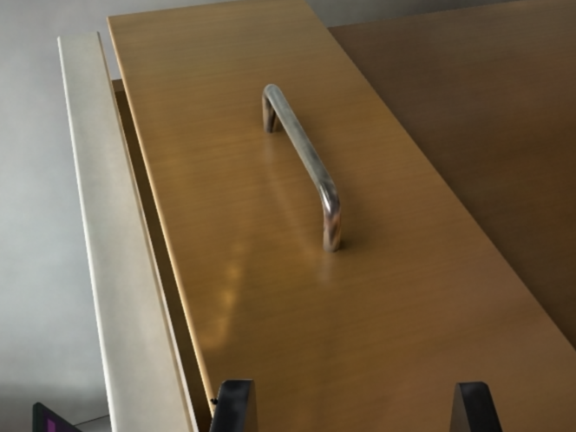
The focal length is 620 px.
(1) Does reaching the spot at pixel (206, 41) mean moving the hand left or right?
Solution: Left
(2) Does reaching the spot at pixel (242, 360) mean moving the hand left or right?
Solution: Left
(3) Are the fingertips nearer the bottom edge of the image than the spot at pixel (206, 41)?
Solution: Yes
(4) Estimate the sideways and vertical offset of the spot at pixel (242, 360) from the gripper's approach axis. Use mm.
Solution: 41 mm to the left, 57 mm down
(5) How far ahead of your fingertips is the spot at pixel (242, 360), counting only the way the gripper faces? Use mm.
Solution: 85 mm
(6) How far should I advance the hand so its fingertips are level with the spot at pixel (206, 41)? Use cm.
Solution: 33.9 cm
